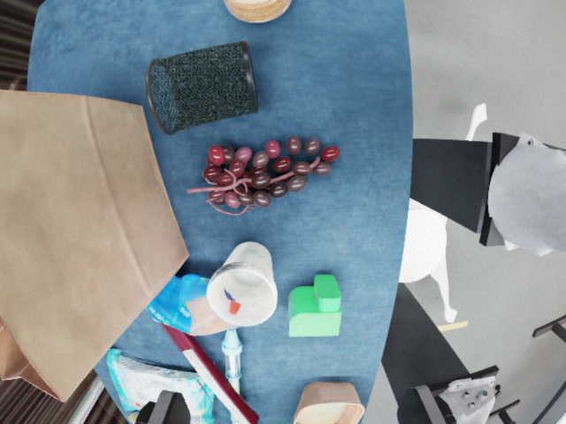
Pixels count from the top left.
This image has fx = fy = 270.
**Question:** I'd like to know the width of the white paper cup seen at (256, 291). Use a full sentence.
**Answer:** The real-world width of the white paper cup seen at (256, 291) is close to 6.8 cm.

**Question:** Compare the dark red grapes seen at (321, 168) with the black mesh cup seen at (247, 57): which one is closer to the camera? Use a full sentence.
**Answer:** Weighing the dark red grapes seen at (321, 168) against the black mesh cup seen at (247, 57) for camera distance, the nearer is the black mesh cup.

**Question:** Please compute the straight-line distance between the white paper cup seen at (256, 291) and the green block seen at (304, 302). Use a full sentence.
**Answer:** The 3D distance between the white paper cup seen at (256, 291) and the green block seen at (304, 302) comes to 6.0 cm.

